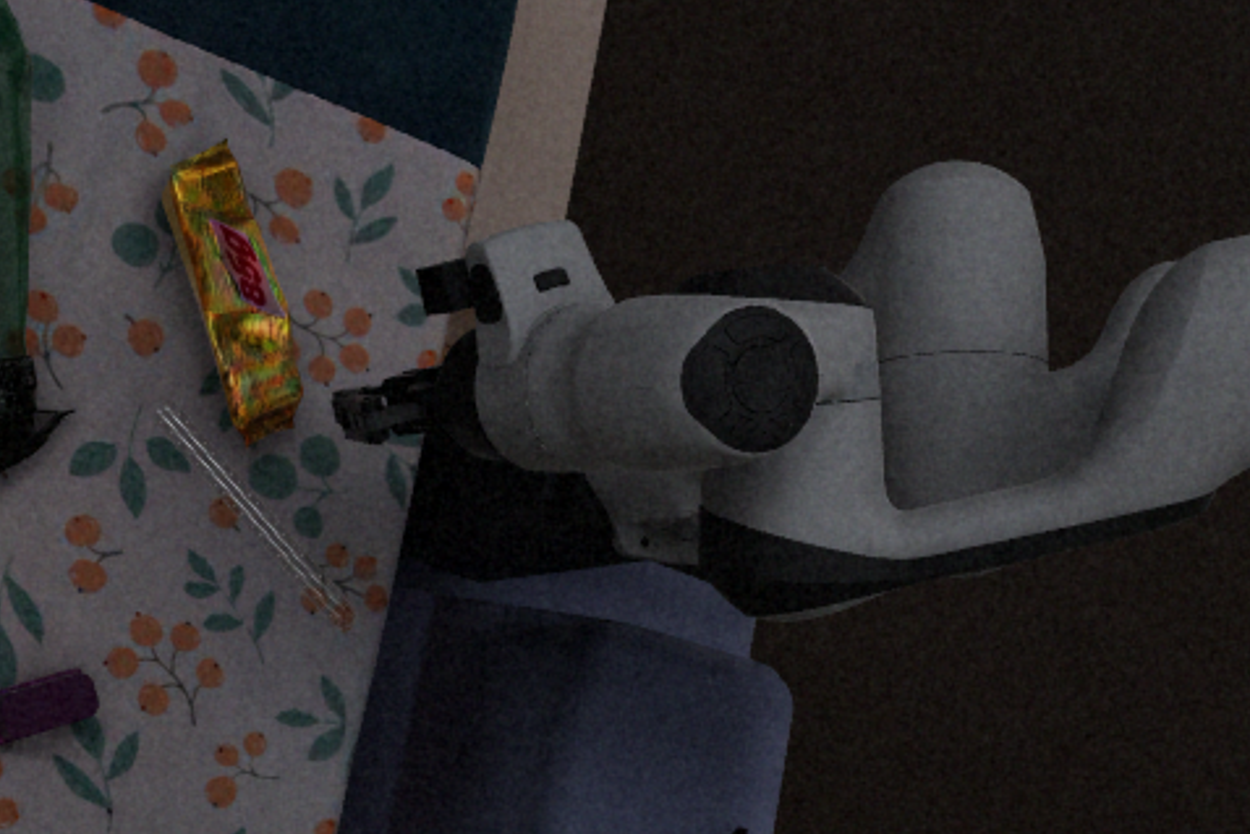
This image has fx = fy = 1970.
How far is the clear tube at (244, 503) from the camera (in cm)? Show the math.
Real size ≈ 19.6 cm
Edges: (161, 407), (350, 625)
Apparent size = √((350 − 161)² + (625 − 407)²) = 289 px
Distance from the camera = focal length × real size ÷ apparent size = 1970 × 19.6 ÷ 289 = 133.6 cm
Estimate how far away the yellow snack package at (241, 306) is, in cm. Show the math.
Real size ≈ 19.0 cm
Edges: (194, 156), (281, 431)
Apparent size = √((281 − 194)² + (431 − 156)²) = 288 px
Distance from the camera = focal length × real size ÷ apparent size = 1970 × 19.0 ÷ 288 = 130.0 cm
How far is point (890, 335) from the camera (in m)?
1.189
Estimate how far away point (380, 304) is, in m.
1.411
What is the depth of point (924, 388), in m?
1.169
